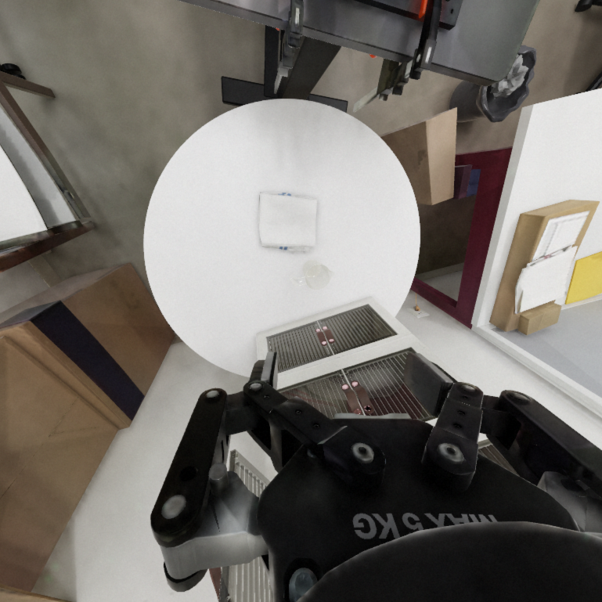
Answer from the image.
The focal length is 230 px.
**Question:** How far off is the spot at pixel (41,394) from whoever took this picture?
**Answer:** 27 inches

**Question:** Q: distance between the spot at pixel (269,159) and the clamp at pixel (391,72)?
**Answer:** 12 inches

**Question:** What distance separates the big carton at pixel (70,326) from the white folded cloth at pixel (287,221)?
**Answer:** 35 inches

